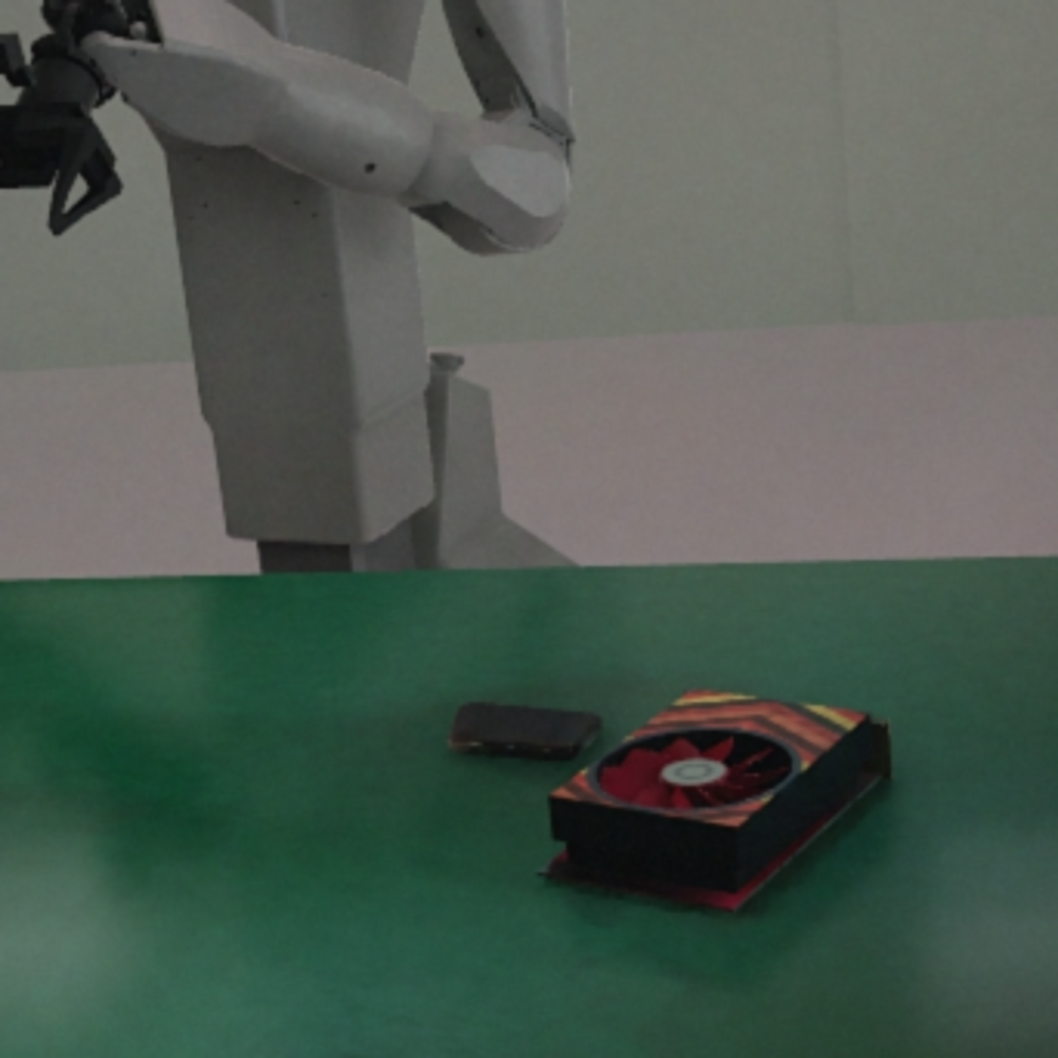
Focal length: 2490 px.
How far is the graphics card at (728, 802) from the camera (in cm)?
126.8
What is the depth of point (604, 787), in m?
1.228
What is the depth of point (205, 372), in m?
2.446
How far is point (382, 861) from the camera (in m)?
1.255
